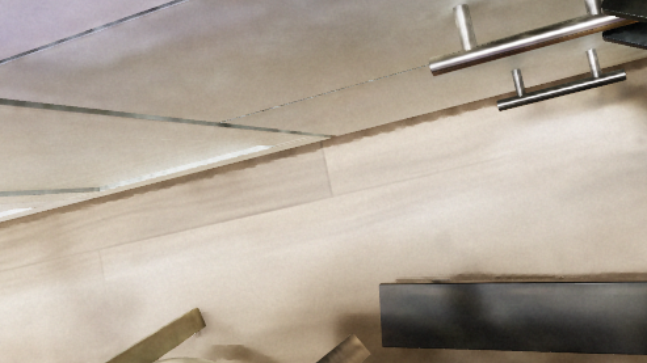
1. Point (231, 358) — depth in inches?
45.0
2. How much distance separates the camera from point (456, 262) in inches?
39.2
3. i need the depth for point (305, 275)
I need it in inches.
42.9
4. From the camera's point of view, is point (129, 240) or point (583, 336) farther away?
point (129, 240)
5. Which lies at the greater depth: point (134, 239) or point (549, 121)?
point (134, 239)
